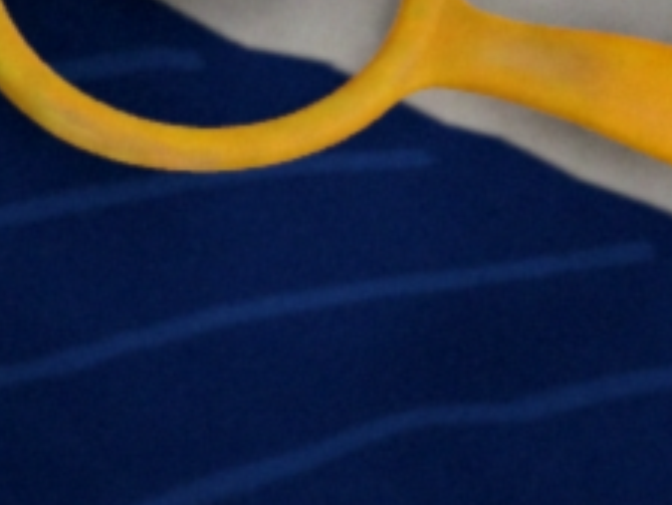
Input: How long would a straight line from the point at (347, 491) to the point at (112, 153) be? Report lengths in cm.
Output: approximately 5.6 centimeters
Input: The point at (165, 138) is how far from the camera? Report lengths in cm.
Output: approximately 71.4 centimeters
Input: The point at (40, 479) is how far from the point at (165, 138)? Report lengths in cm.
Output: approximately 5.0 centimeters
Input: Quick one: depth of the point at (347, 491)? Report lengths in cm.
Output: approximately 68.6 centimeters
